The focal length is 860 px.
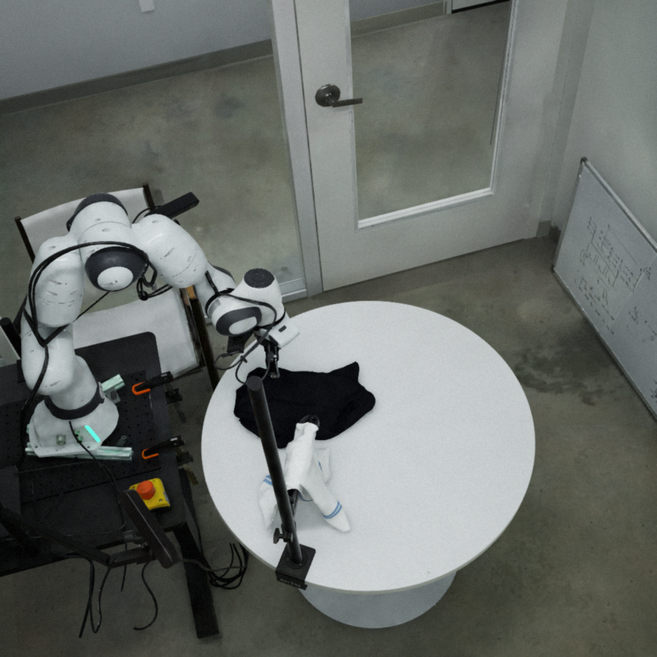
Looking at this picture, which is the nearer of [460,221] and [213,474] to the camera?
[213,474]

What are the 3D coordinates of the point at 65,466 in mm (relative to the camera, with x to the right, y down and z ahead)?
(-654, 344, 2145)

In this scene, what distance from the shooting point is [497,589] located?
2.767 m

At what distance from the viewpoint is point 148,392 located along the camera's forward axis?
2265 mm

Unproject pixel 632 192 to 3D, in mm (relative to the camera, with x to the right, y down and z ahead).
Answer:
(1038, -466, 2945)

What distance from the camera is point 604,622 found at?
2682 millimetres

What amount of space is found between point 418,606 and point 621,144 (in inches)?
66.18

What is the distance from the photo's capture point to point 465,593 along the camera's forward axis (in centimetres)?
276.5

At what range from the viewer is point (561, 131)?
3267mm

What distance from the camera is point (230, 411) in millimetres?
2397

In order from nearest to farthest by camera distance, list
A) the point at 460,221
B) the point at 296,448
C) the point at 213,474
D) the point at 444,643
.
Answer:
the point at 296,448 → the point at 213,474 → the point at 444,643 → the point at 460,221

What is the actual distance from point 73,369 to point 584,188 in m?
2.084

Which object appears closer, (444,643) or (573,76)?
(444,643)

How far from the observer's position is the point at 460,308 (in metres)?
3.491

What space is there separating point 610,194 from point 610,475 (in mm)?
983

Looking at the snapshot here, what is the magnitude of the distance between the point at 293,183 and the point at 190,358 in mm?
739

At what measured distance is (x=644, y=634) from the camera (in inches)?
104.37
